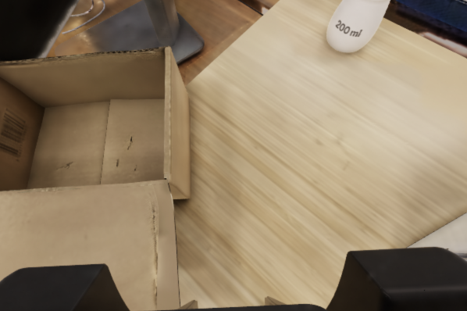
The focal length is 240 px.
> the surface at (x=3, y=205) or the surface at (x=98, y=84) closer to fingers
The surface at (x=3, y=205)
